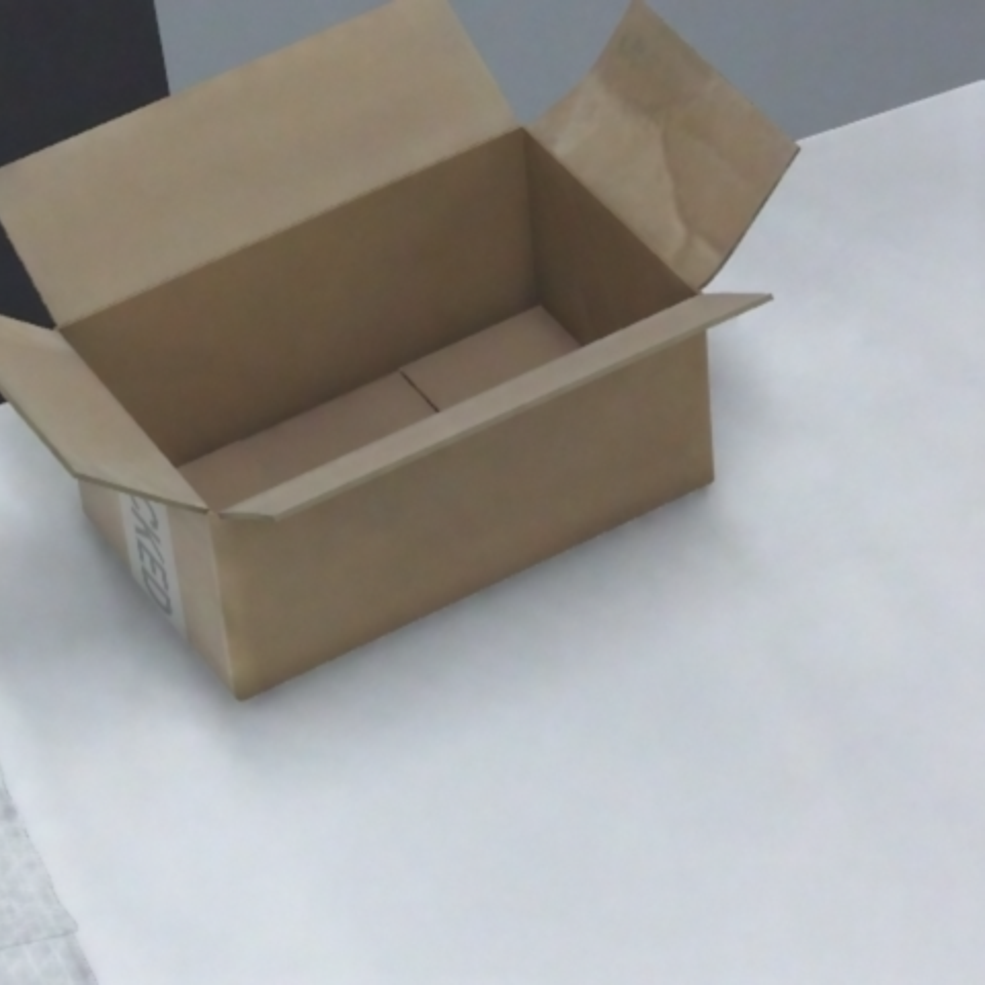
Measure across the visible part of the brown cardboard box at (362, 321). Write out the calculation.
Real span ≈ 32.3 cm
Edge pixels: (59, 463), (779, 127)
Span in the image = √((779 − 59)² + (463 − 127)²) = 795 px
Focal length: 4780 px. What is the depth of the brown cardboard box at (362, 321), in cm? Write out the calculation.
Depth = focal length × real span ÷ span in the image = 4780 × 32.3 ÷ 795 = 194.2 cm
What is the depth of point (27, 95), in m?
2.527
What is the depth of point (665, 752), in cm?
184.2
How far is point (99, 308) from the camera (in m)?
1.930
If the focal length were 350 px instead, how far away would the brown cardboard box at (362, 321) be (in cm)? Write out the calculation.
Depth = focal length × real span ÷ span in the image = 350 × 32.3 ÷ 795 = 14.2 cm
